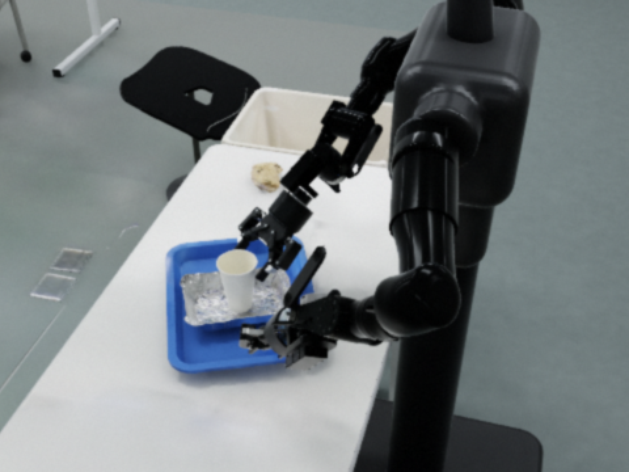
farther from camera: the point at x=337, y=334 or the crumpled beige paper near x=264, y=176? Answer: The crumpled beige paper near x=264, y=176
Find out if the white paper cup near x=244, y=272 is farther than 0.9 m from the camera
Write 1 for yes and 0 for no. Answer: 1
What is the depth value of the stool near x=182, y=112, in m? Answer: 2.88 m
